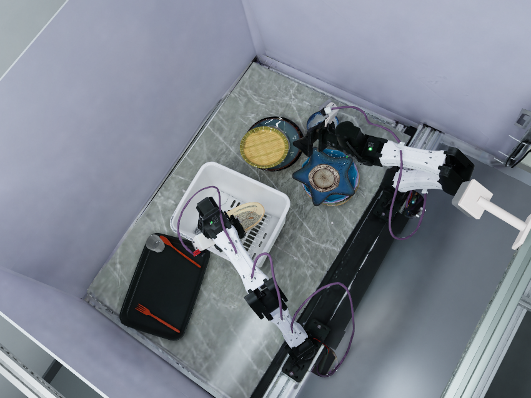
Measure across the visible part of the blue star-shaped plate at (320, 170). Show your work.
True span ≈ 19.2 cm
Edges: (298, 181), (351, 165)
Apparent span = √((351 - 298)² + (181 - 165)²) = 55 px
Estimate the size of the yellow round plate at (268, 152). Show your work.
True span ≈ 17.9 cm
Edges: (239, 147), (288, 147)
Apparent span = 288 - 239 = 49 px
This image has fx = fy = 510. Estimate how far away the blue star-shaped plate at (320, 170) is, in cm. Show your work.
Depth = focal length · true span / apparent span = 510 · 19.2 / 55 = 178.0 cm
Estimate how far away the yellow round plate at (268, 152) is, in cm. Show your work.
Depth = focal length · true span / apparent span = 510 · 17.9 / 49 = 186.3 cm
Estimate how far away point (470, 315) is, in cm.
160.2
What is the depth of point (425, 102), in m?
1.76
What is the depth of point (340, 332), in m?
1.65
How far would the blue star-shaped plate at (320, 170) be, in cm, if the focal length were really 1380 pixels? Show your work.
Depth = focal length · true span / apparent span = 1380 · 19.2 / 55 = 481.7 cm
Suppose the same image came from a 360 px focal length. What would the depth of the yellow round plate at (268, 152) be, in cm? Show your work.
Depth = focal length · true span / apparent span = 360 · 17.9 / 49 = 131.5 cm
